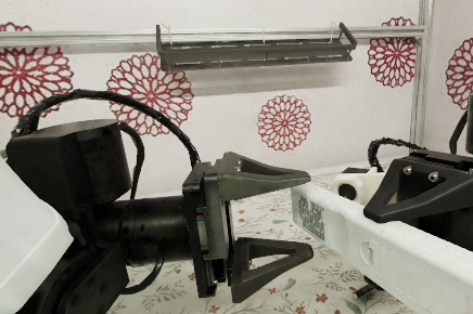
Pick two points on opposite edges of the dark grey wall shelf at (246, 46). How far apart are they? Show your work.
Physical size ≈ 48.9 cm
Edge pixels: (156, 48), (356, 44)
Size in pixels = √((356 - 156)² + (48 - 44)²) = 200 px
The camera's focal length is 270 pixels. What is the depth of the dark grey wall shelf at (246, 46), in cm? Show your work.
Depth = focal length · physical size / size in pixels = 270 · 48.9 / 200 = 66.0 cm
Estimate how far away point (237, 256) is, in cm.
25.6
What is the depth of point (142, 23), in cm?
65.4
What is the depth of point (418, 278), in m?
0.157
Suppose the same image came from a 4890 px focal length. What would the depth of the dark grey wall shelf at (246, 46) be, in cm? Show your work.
Depth = focal length · physical size / size in pixels = 4890 · 48.9 / 200 = 1195.6 cm
